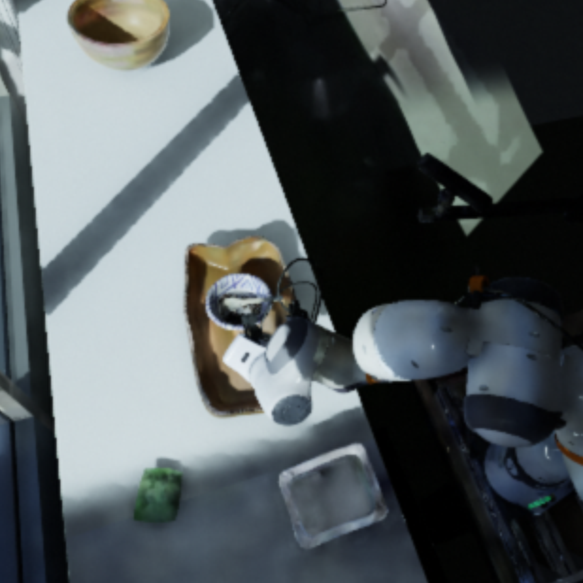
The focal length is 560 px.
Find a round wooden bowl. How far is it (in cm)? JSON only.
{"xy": [123, 14], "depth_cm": 183.1}
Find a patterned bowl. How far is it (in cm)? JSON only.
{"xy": [246, 287], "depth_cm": 133.7}
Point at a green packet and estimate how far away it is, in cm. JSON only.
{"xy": [159, 499], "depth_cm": 112.0}
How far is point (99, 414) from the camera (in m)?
1.220
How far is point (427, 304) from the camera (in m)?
0.736
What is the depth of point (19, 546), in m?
1.319
